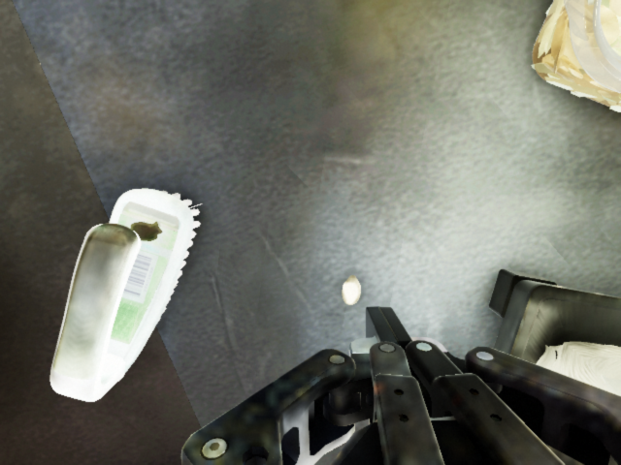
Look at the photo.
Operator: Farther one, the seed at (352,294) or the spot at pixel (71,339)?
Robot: the seed at (352,294)
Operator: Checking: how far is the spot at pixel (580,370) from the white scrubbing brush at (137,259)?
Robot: about 8.6 in
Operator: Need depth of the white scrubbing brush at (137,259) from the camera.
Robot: about 7.0 in
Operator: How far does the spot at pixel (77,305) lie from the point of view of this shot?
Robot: about 5.6 in
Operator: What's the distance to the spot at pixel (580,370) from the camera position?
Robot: about 6.1 in
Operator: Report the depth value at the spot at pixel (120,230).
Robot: about 5.7 in
